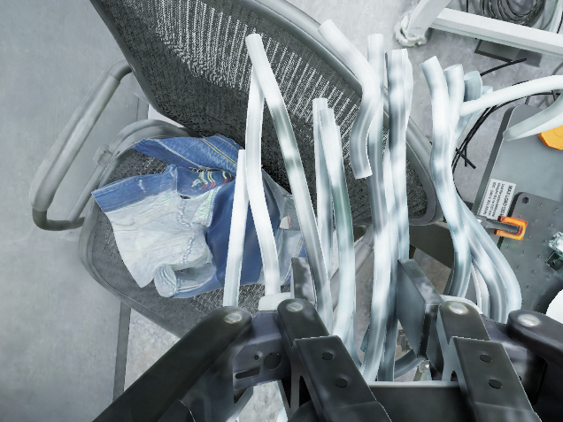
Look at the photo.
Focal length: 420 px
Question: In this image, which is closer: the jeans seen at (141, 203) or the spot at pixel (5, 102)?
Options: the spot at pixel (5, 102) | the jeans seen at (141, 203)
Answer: the jeans seen at (141, 203)

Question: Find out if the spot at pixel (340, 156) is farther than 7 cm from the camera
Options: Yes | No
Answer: Yes

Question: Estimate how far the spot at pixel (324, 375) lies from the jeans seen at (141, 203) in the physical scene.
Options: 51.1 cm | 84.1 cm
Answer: 84.1 cm

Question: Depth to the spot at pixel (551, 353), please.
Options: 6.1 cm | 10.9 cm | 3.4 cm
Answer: 10.9 cm

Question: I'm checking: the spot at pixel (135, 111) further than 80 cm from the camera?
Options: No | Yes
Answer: Yes

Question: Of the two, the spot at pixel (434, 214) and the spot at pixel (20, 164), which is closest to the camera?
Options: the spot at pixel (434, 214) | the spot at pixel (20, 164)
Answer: the spot at pixel (434, 214)

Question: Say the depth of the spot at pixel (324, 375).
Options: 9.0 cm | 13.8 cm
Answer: 9.0 cm

